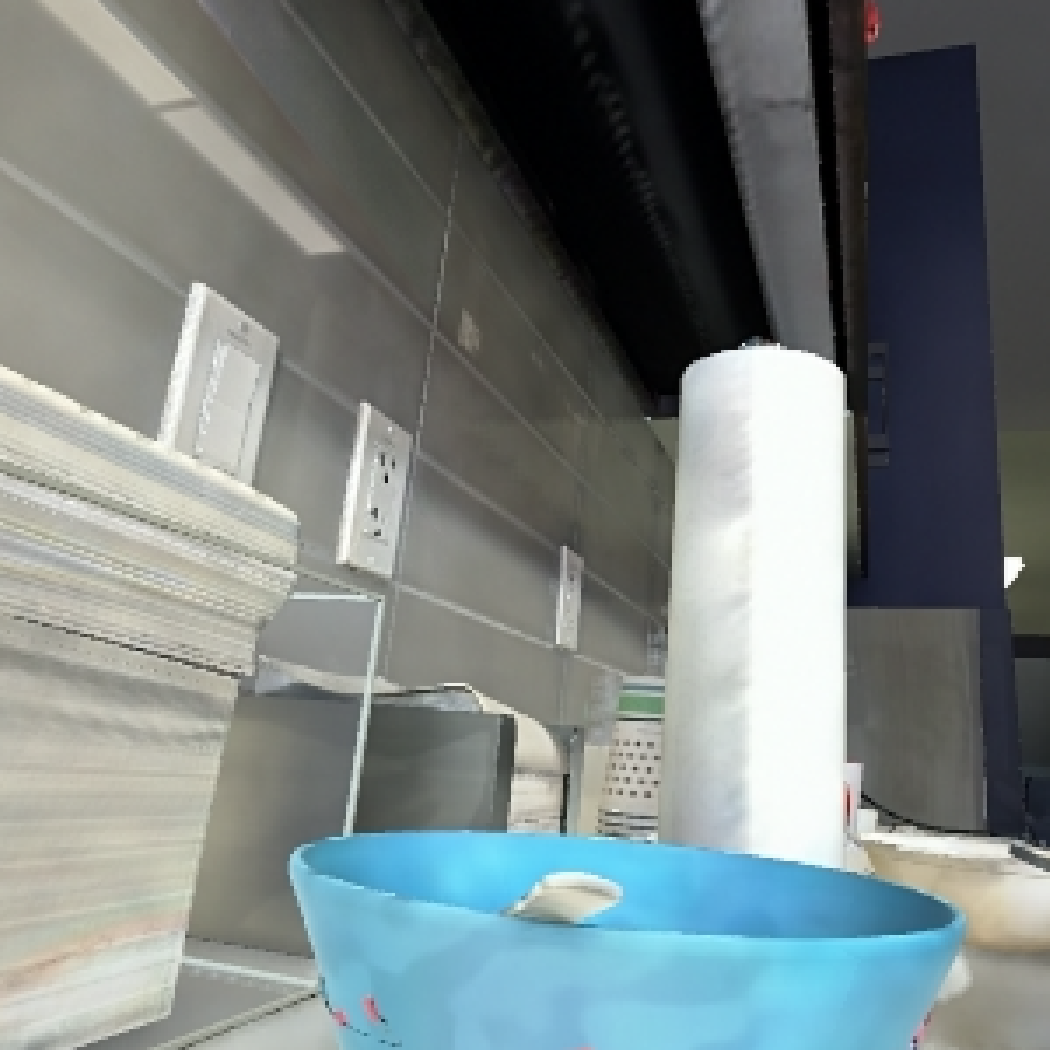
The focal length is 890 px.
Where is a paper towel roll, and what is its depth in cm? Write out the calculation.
Location: (754, 565)
Edge pixels: (668, 609), (842, 609)
Apparent span = 842 - 668 = 174 px
Actual span ~ 9.3 cm
Distance from the camera = focal length * actual span / apparent span = 890 * 9.3 / 174 = 47.6 cm
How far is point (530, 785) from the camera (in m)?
0.46
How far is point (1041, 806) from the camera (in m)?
1.75
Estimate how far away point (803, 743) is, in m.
0.45
